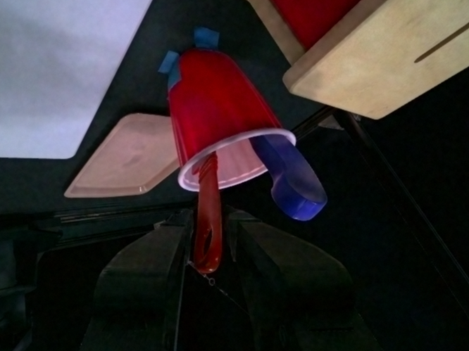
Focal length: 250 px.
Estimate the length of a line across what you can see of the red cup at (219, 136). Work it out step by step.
Actual size ~ 13.9 cm
Endpoints: (164, 60), (250, 178)
Size in pixels = sqrt((250 - 164)**2 + (178 - 60)**2) = 146 px
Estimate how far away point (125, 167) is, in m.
0.380
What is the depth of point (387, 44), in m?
0.123
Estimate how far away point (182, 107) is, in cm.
19.7
